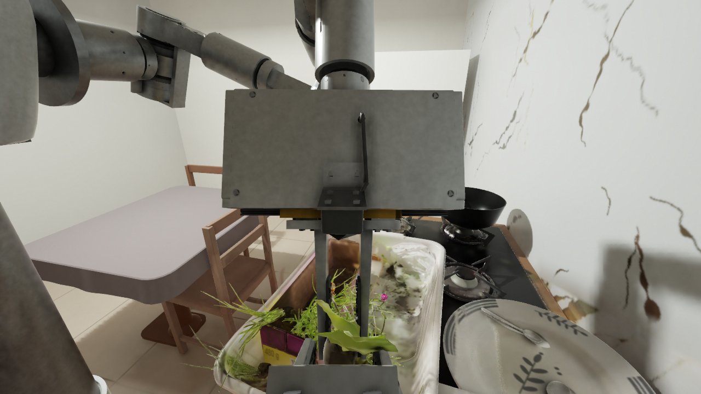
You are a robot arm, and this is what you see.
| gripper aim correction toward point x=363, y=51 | Right by 1.3cm, up by 20.1cm |
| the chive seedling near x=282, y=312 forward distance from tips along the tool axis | 24.8cm |
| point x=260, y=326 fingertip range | 23.8cm |
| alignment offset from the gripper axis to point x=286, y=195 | Left by 4.0cm, up by 9.8cm |
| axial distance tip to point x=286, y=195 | 1.8cm |
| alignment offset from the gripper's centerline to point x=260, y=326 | Left by 11.6cm, down by 6.7cm |
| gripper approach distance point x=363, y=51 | 2.4cm |
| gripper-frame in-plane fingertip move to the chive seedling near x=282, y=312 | Left by 10.0cm, down by 6.9cm |
